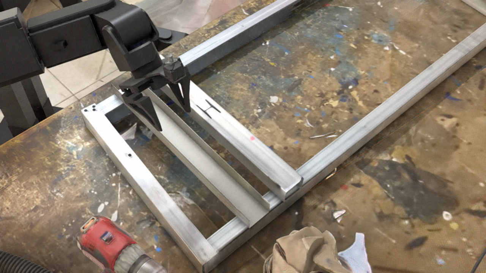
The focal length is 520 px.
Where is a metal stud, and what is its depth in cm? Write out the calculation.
Pixel: (267, 162)
Opposite edges: (223, 146), (242, 125)
Size in the image = √((242 - 223)² + (146 - 125)²) = 28 px
Real size ≈ 6.0 cm
Distance from the camera = focal length · real size / size in the image = 520 · 6.0 / 28 = 111.4 cm
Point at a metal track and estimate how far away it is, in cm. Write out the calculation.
Pixel: (216, 176)
Opposite edges: (179, 158), (199, 137)
Size in the image = √((199 - 179)² + (158 - 137)²) = 29 px
Real size ≈ 6.1 cm
Distance from the camera = focal length · real size / size in the image = 520 · 6.1 / 29 = 109.4 cm
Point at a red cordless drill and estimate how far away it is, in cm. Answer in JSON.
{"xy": [120, 253], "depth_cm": 74.5}
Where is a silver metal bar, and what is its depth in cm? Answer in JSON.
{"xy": [195, 242], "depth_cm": 95.2}
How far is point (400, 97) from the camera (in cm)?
119.7
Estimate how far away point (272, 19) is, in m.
1.419
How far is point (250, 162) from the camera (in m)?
1.030
